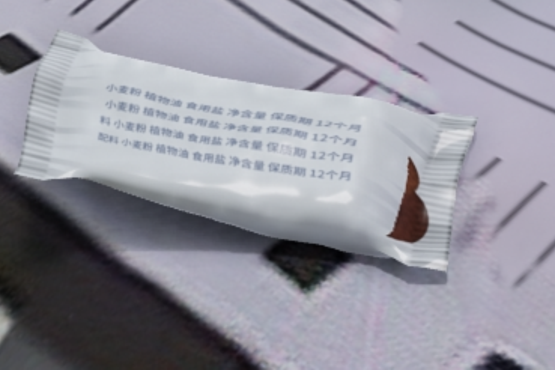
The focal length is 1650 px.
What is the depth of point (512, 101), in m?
0.38
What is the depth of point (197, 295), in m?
0.34
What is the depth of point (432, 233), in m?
0.35
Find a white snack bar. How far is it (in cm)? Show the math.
Pixel: (254, 172)
Edges: (28, 104), (455, 194)
Size in the image = sqrt((455 - 28)^2 + (194 - 104)^2) = 436 px
Physical size ≈ 9.7 cm
Distance from the camera = focal length * physical size / size in the image = 1650 * 9.7 / 436 = 36.7 cm
